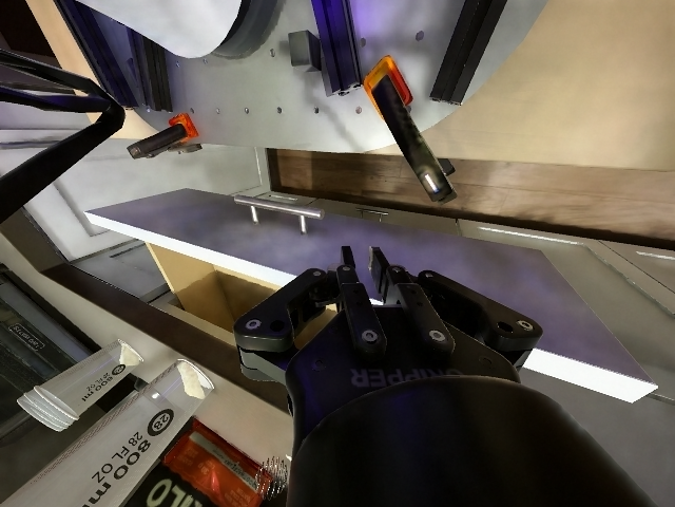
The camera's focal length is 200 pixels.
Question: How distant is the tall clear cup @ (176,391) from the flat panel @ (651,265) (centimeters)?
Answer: 108.8 cm

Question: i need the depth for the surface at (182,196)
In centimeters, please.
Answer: 37.1 cm

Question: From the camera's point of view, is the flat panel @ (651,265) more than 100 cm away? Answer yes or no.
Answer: no

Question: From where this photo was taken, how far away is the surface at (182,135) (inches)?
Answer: 9.5 in

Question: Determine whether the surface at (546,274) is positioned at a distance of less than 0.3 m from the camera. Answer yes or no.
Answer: yes

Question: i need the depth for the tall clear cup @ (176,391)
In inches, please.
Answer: 10.4 in

